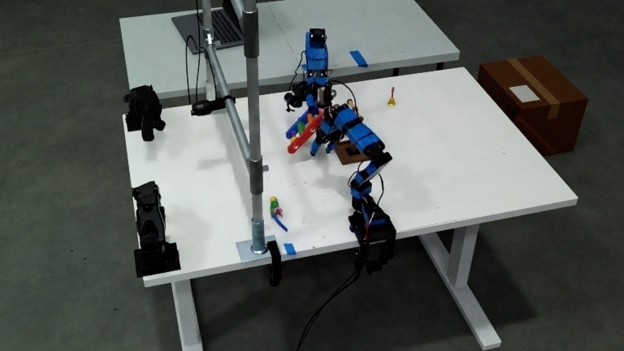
<question>Work out how much farther the spot at pixel column 120, row 155 lies from the camera than the blue bar at pixel column 289, row 133 does. Answer in m. Return JSON.</question>
<answer>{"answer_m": 1.24}</answer>
<question>What is the distance between the spot at pixel column 120, row 155 and the toy bird at pixel column 275, row 206, measured point to point? Answer in m. Return JSON.</question>
<answer>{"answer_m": 1.66}</answer>
<question>am i right that the toy bird at pixel column 275, row 206 is further from camera than the spot at pixel column 44, row 303
Return JSON.</question>
<answer>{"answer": false}</answer>
<question>Is the spot at pixel column 422, row 212 set back farther from the camera than the spot at pixel column 202, row 326? Return JSON.</question>
<answer>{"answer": false}</answer>
<question>Can you measure the spot at pixel column 370, row 330 to the blue bar at pixel column 289, row 133? Answer in m. Return JSON.</question>
<answer>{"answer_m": 0.86}</answer>
<question>I'd like the distance from the camera to the spot at pixel column 121, row 116. Answer in m. Return JSON.</question>
<answer>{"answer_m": 3.64}</answer>
